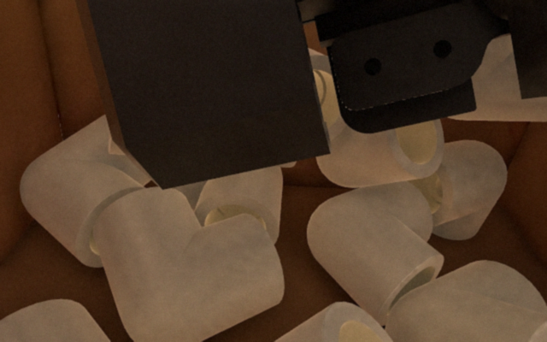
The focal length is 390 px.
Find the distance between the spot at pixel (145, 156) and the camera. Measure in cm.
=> Somewhere near 6.8 centimetres.
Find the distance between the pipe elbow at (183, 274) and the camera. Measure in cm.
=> Somewhere near 10.9 centimetres.
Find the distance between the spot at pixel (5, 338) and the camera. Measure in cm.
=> Somewhere near 8.8 centimetres.
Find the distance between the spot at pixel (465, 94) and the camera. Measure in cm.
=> Somewhere near 8.5 centimetres.
